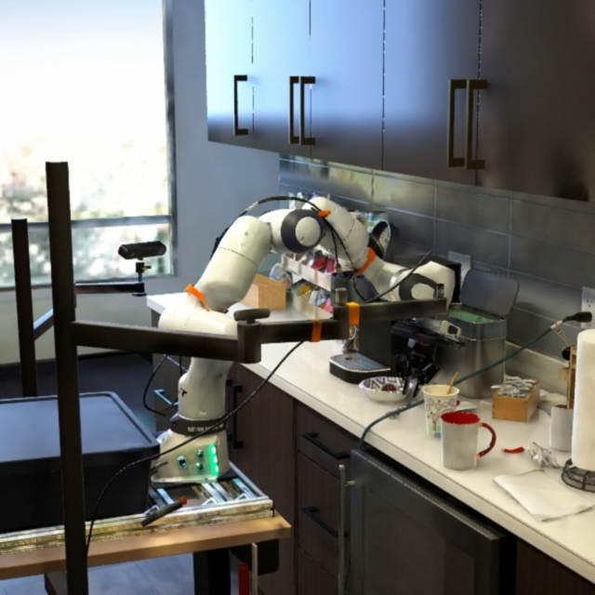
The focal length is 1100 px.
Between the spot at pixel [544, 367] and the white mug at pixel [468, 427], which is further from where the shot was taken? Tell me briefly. The spot at pixel [544, 367] is deeper.
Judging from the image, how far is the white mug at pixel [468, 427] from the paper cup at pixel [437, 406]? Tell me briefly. About 0.22 m, straight-line.
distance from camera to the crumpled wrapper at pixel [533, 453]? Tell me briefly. 2.53 m, roughly.
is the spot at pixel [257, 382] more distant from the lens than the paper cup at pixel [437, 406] yes
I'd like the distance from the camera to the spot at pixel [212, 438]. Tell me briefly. That's 2.57 m.
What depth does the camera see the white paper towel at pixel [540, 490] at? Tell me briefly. I'd say 2.34 m.
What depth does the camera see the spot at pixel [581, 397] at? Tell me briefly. Roughly 2.34 m.
